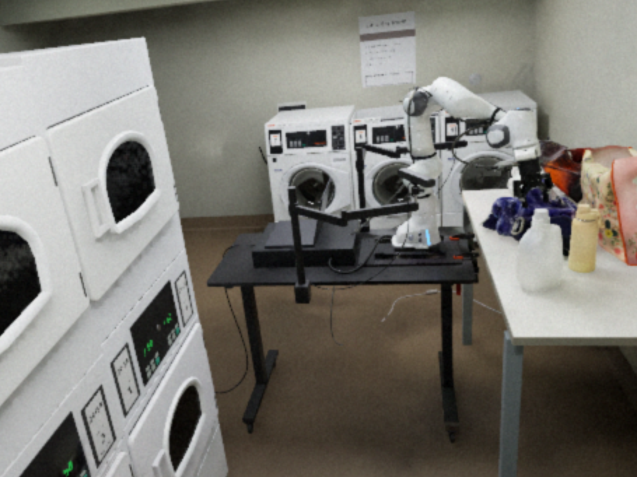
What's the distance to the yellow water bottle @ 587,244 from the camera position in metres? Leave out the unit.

2.15

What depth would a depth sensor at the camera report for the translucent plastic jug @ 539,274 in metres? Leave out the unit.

2.05

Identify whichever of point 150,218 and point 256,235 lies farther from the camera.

point 256,235

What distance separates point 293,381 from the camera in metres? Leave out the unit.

3.24

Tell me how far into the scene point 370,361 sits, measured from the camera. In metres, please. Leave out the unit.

3.36

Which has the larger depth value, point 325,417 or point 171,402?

point 325,417

